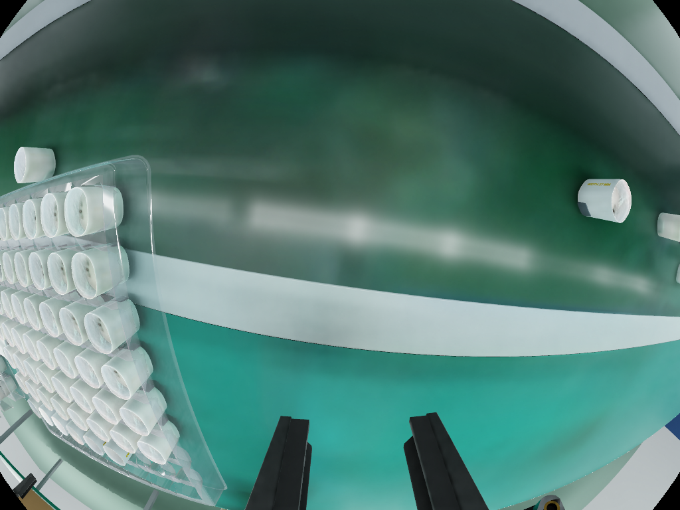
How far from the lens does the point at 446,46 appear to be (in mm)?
131

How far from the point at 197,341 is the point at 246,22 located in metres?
0.219

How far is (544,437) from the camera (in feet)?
0.679

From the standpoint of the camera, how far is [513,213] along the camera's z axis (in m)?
0.154

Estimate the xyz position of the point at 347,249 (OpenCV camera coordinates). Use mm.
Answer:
(4, -3, 159)

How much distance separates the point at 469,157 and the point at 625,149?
181 millimetres

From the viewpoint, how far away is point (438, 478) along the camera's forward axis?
0.223 feet

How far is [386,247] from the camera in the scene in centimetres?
15.9

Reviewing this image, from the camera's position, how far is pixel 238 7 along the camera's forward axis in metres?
0.124

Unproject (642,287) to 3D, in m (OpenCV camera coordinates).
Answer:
(0.325, 0.035, 0.169)

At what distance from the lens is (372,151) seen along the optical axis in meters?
0.147

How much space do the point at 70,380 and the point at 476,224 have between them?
0.365 metres

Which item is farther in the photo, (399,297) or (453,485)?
(399,297)

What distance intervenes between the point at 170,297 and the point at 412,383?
0.181 m

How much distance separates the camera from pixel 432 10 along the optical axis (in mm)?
125

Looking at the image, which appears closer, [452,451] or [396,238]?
[452,451]

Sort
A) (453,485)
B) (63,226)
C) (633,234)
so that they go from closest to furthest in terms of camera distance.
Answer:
(453,485)
(63,226)
(633,234)
